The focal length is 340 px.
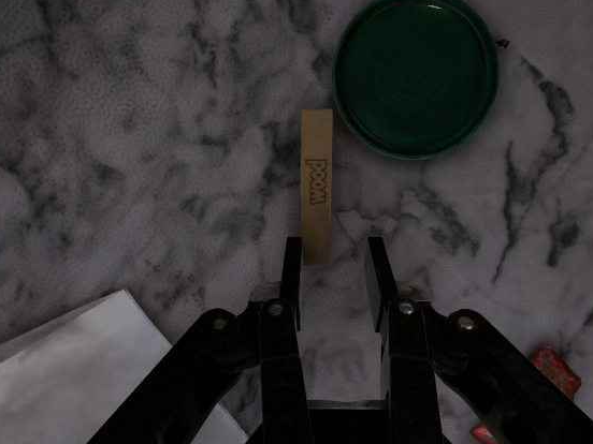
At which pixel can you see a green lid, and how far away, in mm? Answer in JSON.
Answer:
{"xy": [430, 58], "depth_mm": 169}

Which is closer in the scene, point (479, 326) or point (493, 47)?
point (479, 326)

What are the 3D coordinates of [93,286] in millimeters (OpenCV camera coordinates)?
(-113, 36, 197)

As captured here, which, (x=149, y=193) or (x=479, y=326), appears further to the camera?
(x=149, y=193)

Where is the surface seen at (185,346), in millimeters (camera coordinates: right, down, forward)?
(-34, 38, 106)

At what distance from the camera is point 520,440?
98 millimetres

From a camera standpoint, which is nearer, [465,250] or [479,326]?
[479,326]

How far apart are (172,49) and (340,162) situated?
0.109 m

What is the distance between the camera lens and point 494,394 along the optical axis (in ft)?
0.357

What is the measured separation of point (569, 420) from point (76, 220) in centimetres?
22.7

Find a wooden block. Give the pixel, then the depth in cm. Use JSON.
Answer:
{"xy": [317, 210], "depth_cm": 16.0}

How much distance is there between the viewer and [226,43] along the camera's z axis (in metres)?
0.180

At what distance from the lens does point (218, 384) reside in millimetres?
120

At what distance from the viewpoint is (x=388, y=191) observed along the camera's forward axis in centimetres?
18.3

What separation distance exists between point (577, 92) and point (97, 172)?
265mm

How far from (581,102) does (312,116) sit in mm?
149

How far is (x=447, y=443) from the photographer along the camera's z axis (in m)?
0.084

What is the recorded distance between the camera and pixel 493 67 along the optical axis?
169 mm

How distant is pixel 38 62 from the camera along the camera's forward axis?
187 millimetres
